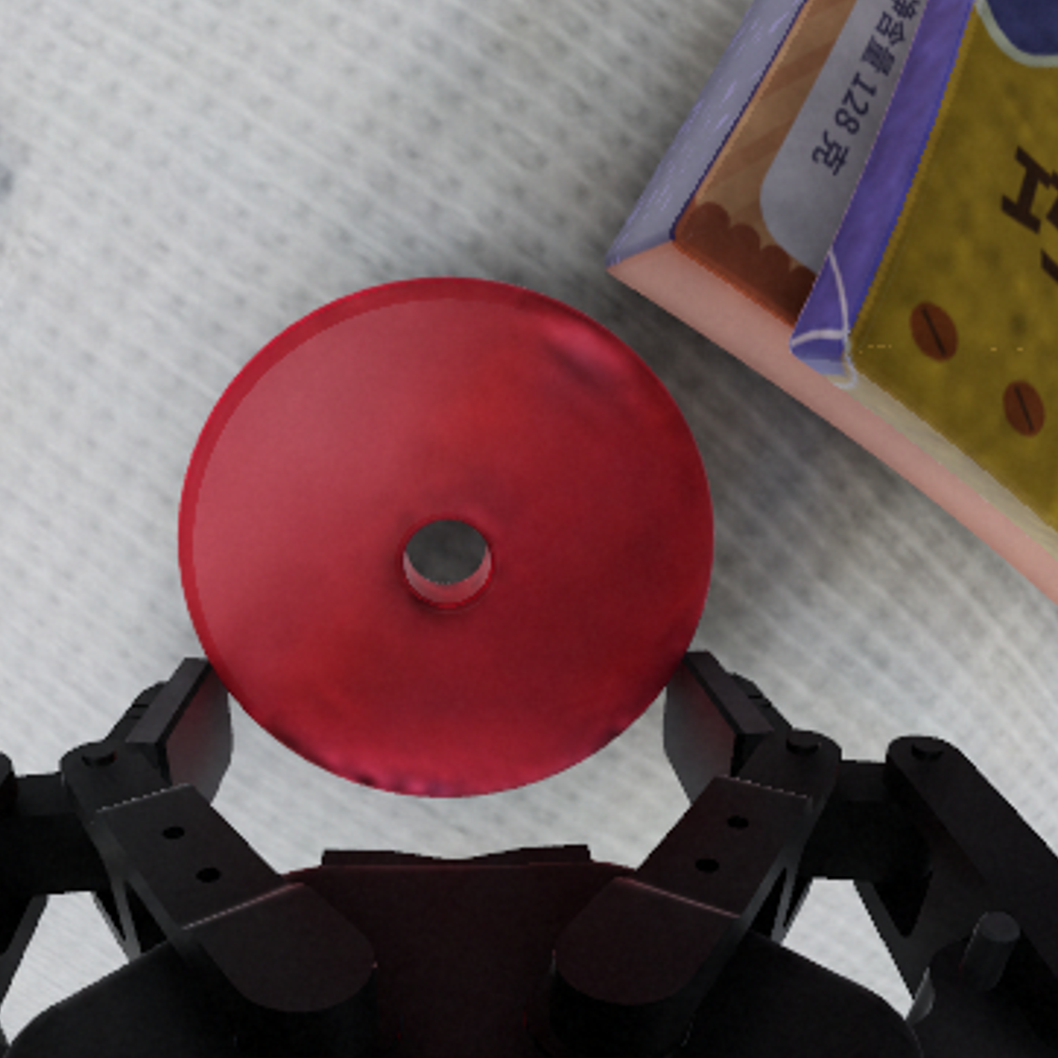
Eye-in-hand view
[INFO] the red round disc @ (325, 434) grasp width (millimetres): 92
